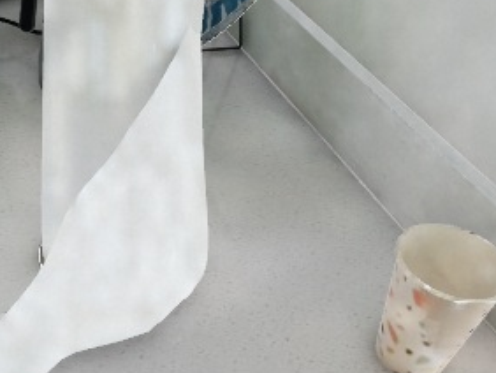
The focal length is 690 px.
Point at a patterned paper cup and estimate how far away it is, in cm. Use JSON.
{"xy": [449, 273], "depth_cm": 58.3}
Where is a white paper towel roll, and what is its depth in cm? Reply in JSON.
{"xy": [127, 275], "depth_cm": 48.4}
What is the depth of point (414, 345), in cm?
55.1
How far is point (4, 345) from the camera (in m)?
0.37
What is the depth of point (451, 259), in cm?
57.7
